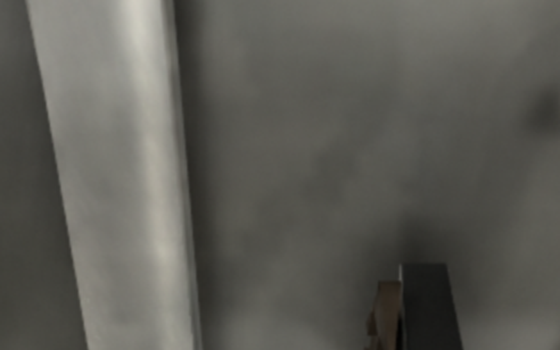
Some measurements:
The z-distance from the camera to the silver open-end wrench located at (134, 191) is 10.9 cm.
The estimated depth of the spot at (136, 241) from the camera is 11.3 cm.
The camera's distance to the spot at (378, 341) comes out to 10.6 cm.
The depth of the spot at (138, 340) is 12.1 cm.
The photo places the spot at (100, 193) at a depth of 10.9 cm.
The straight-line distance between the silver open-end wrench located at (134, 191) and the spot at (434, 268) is 2.7 cm.
